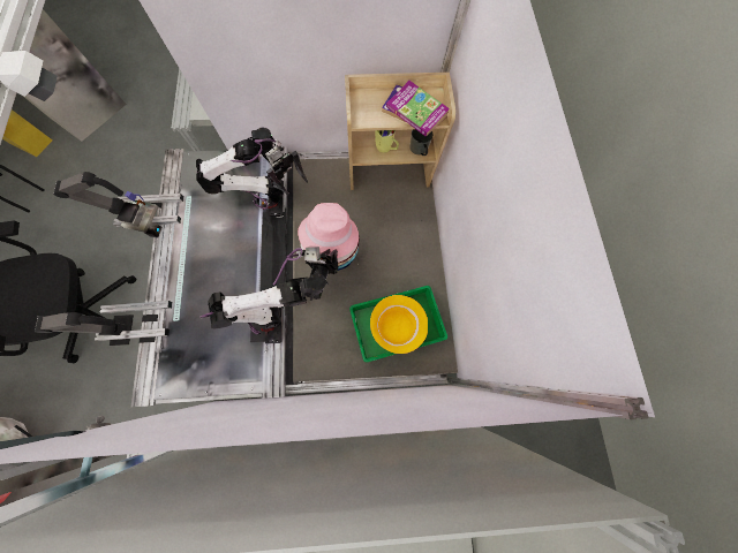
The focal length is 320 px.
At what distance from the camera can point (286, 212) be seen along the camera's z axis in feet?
5.189

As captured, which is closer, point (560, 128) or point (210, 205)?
point (560, 128)

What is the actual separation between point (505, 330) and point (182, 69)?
150.7 centimetres

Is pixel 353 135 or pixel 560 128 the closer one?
pixel 560 128

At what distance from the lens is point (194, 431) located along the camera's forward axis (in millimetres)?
610

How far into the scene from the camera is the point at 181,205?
156.3 centimetres

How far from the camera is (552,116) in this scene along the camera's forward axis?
26.69 inches

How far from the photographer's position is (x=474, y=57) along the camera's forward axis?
105.1cm

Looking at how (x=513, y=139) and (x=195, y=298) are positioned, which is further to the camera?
(x=195, y=298)

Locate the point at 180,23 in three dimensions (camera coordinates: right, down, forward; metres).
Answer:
(-0.634, -0.851, 1.070)

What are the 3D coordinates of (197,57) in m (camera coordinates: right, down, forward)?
(-0.637, -0.818, 1.185)

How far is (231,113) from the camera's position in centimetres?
144.7

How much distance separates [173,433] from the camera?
59.9 cm

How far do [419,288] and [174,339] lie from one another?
109.2 cm

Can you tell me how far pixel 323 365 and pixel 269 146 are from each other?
0.912 m

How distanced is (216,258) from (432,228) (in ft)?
3.439

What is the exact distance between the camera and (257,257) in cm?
150.1

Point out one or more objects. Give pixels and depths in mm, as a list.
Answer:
- wooden shelf (360, 115): 1223 mm
- yellow hat (394, 323): 1433 mm
- pink hat (329, 224): 1157 mm
